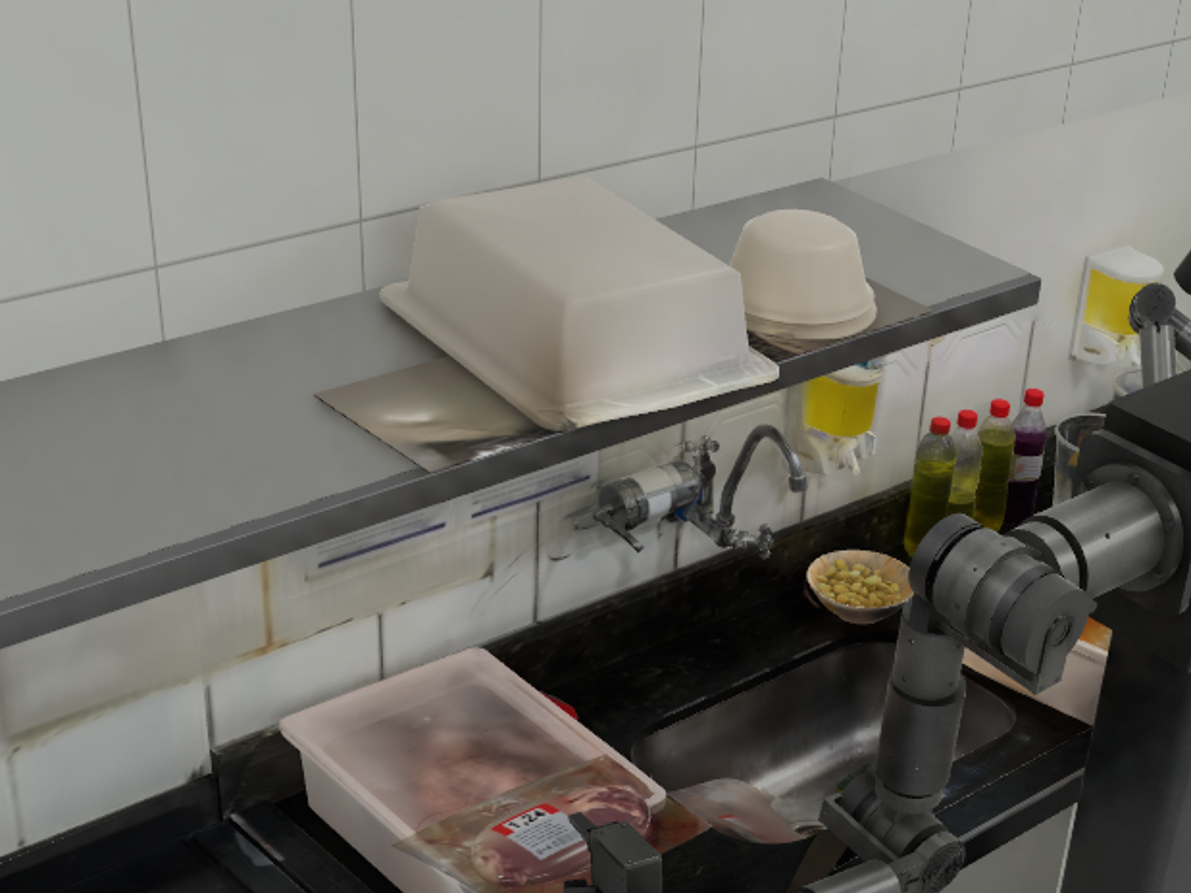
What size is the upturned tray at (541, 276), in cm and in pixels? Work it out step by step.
Actual size ≈ 38.2 cm
Edges: (419, 211), (715, 396)
Apparent size = √((715 − 419)² + (396 − 211)²) = 349 px
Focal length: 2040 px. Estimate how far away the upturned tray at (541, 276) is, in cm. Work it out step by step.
Depth = focal length × actual size ÷ apparent size = 2040 × 38.2 ÷ 349 = 223.3 cm
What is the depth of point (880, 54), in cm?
268.0
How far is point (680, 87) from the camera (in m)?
2.462
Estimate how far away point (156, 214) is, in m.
2.046
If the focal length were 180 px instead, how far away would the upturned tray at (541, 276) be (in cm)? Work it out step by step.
Depth = focal length × actual size ÷ apparent size = 180 × 38.2 ÷ 349 = 19.7 cm
